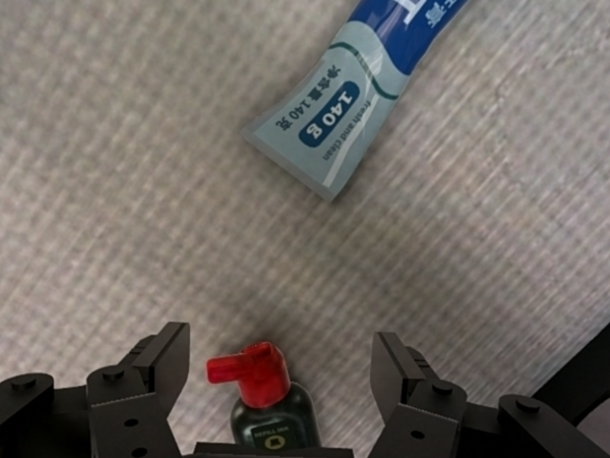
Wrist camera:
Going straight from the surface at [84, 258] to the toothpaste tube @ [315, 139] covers 14 cm.
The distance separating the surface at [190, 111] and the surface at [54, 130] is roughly 7 cm.
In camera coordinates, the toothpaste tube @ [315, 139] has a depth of 19 cm.
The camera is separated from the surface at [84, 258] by 22 cm.
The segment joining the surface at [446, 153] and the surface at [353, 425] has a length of 18 cm.
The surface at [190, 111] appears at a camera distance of 20 cm.
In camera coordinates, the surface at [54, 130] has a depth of 20 cm.
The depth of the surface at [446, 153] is 22 cm.
